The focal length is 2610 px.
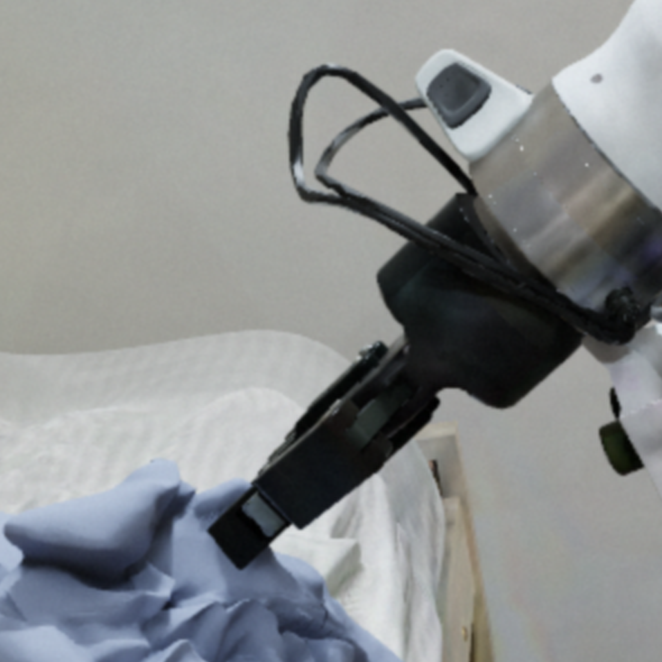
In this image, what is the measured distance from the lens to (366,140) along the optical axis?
2.850 metres

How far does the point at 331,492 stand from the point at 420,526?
1.491 m

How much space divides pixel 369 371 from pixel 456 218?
2.76 inches

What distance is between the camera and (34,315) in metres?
2.918

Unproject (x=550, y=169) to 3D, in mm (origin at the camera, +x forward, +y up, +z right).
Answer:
(967, 59, 81)

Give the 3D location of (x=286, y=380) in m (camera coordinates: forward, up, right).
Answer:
(2.449, -0.046, -0.042)

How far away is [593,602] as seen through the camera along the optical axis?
293.0 cm

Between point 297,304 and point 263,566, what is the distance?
1.842 metres

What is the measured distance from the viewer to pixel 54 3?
9.345 feet

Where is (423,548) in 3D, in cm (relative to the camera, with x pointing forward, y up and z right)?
(245.6, -20.5, 8.7)

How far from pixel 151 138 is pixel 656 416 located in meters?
1.949

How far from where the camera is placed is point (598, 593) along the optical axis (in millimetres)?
2928

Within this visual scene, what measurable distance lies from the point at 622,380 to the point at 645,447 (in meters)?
0.031

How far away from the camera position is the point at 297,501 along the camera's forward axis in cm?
100.4

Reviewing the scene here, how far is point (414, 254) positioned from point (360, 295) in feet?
6.168

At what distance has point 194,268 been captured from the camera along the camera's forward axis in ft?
9.491

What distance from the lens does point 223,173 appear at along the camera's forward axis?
9.415ft

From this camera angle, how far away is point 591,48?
281.2cm
